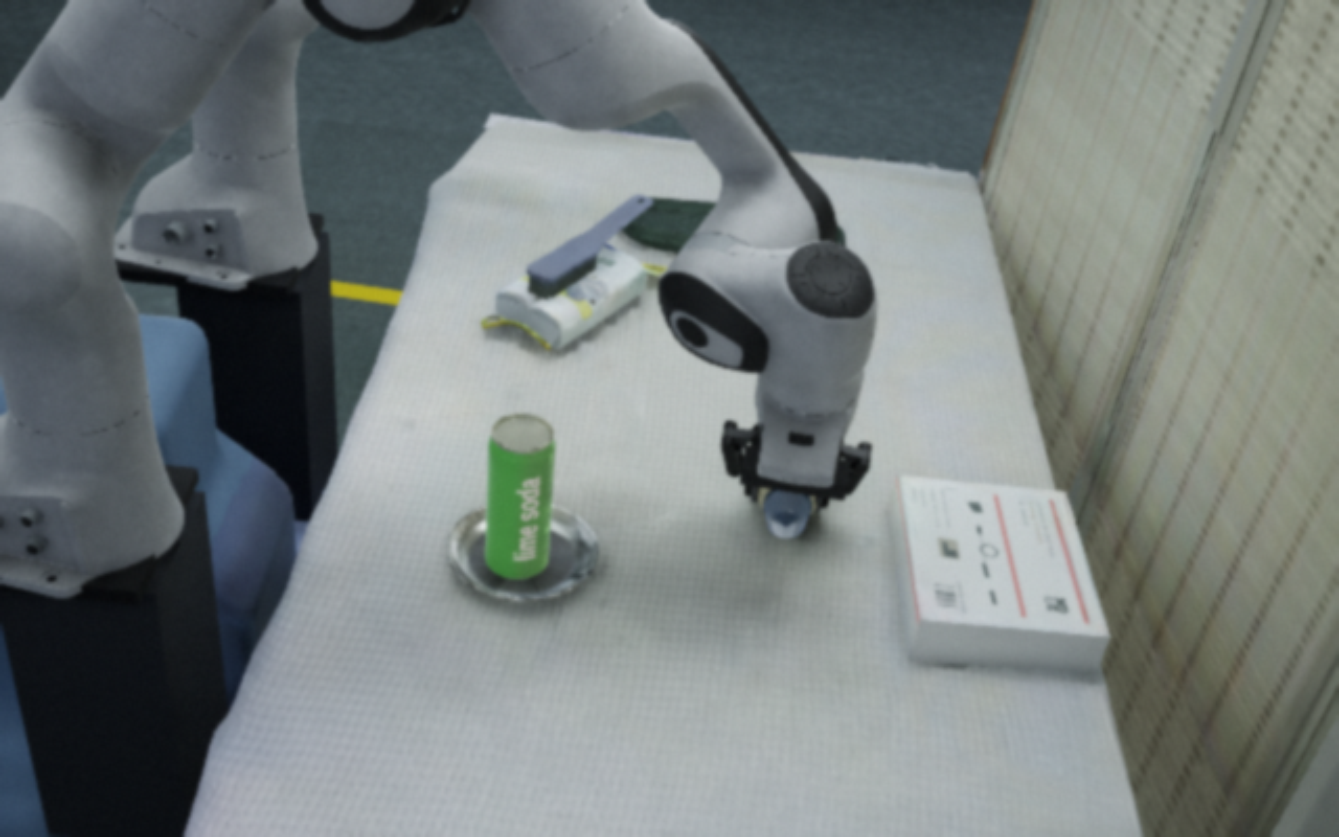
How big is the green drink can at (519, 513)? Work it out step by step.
Physical size ≈ 14.9 cm
Edge pixels: (517, 579), (523, 414)
Apparent size = sqrt((523 - 517)^2 + (579 - 414)^2) = 165 px
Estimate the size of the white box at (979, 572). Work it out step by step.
Physical size ≈ 17.2 cm
Edge pixels: (895, 567), (1091, 580)
Apparent size = sqrt((1091 - 895)^2 + (580 - 567)^2) = 196 px
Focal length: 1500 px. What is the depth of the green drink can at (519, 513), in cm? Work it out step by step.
Distance from the camera = focal length * physical size / apparent size = 1500 * 14.9 / 165 = 135.5 cm
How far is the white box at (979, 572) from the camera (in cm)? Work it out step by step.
Distance from the camera = focal length * physical size / apparent size = 1500 * 17.2 / 196 = 131.6 cm
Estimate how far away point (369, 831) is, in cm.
109.9
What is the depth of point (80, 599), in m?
1.29
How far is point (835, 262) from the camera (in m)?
1.16
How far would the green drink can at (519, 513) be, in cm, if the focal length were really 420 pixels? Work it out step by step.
Distance from the camera = focal length * physical size / apparent size = 420 * 14.9 / 165 = 37.9 cm
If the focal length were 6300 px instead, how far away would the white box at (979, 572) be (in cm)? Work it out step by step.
Distance from the camera = focal length * physical size / apparent size = 6300 * 17.2 / 196 = 552.9 cm
